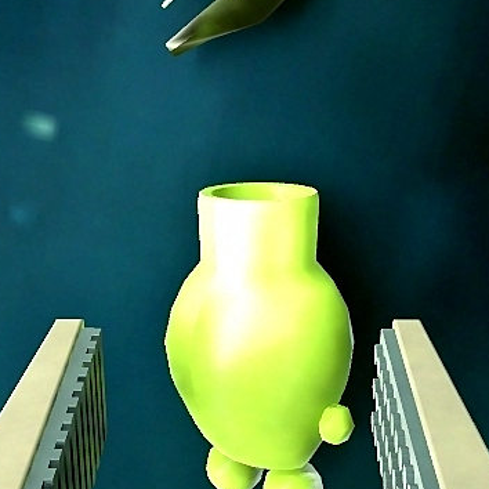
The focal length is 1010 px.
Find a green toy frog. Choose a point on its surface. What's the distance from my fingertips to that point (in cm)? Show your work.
Where the fingertips would meet: pixel (238, 376), depth ≈ 16.2 cm
Green toy frog: pixel (281, 355), depth ≈ 16.0 cm
Ahead = object depth - fingertip depth = 16.0 - 16.2 = -0.2 cm
Right of the fingertips ≈ 0.7 cm
Down from the fingertips ≈ -0.4 cm
Total distance = √(ahead² + right² + down²) = √((-0.2)² + 0.7² + (-0.4)²) = 0.8 cm
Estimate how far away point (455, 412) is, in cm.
13.2
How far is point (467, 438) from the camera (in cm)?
12.6
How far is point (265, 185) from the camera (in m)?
0.18
